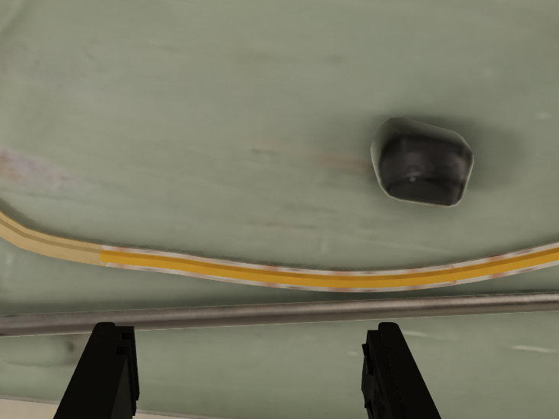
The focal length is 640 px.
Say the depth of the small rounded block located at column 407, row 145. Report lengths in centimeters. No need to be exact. approximately 18 cm
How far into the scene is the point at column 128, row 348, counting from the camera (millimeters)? approximately 114 mm
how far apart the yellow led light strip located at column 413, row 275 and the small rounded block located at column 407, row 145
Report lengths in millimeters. approximately 51 mm
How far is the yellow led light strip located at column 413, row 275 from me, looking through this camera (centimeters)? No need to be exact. approximately 21 cm
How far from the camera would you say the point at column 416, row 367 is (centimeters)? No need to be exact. approximately 11 cm
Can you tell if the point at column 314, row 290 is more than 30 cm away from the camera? no
